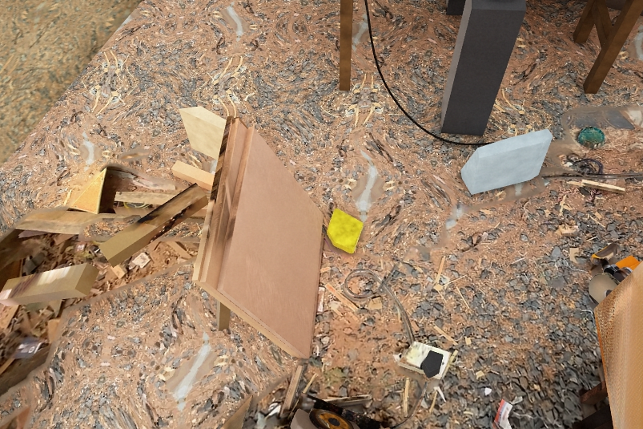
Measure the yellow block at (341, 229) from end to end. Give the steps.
Real size ~ 10.3 cm
Endpoints: (328, 225), (359, 236)
Apparent size = sqrt((359 - 328)**2 + (236 - 225)**2) = 33 px
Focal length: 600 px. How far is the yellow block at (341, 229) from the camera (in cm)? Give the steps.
Distance = focal length * real size / apparent size = 600 * 10.3 / 33 = 187.3 cm
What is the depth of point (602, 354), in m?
1.273
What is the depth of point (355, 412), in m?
1.612
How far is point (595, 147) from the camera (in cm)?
200.4
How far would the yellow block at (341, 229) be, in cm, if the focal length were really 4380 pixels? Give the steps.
Distance = focal length * real size / apparent size = 4380 * 10.3 / 33 = 1367.1 cm
